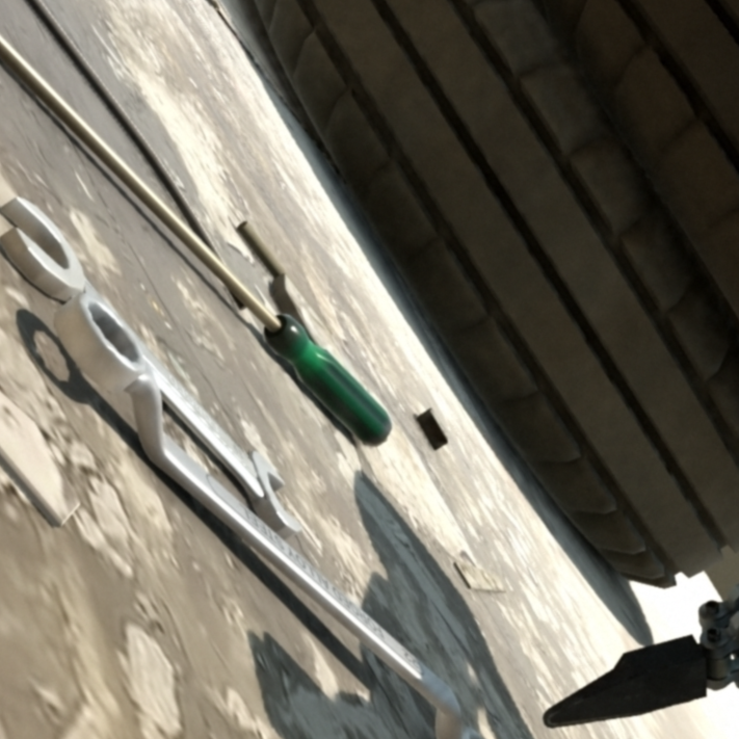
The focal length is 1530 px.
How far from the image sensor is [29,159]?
553mm

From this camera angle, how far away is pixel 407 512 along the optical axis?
84.4 centimetres

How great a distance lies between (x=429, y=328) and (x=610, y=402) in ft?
0.654

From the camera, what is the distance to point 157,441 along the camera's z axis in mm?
468

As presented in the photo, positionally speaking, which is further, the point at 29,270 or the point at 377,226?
the point at 377,226

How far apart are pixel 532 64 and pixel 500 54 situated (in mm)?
34

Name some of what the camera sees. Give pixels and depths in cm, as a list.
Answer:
- long thin curved strand (188,214): 74.6 cm
- silver ring wrench (85,336): 43.6 cm
- black truck tyre (588,293): 152.7 cm
- silver open end wrench (60,264): 49.4 cm
- green handled screwdriver (302,351): 75.1 cm

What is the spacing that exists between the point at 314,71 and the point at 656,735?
755 mm

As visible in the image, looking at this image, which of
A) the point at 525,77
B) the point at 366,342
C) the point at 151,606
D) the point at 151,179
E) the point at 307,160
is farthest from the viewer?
the point at 525,77

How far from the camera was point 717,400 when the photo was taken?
159.2 cm

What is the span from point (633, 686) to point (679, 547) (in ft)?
4.029

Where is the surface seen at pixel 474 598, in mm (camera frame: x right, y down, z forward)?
(61, 132, 882)

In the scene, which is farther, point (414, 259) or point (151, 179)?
point (414, 259)

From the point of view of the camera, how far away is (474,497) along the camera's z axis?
1.140 meters

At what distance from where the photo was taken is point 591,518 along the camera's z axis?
1.680 metres

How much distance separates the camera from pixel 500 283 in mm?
1529

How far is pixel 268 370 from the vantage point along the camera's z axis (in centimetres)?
72.3

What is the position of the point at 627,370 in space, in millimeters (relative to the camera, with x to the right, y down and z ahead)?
(260, 1, 1554)
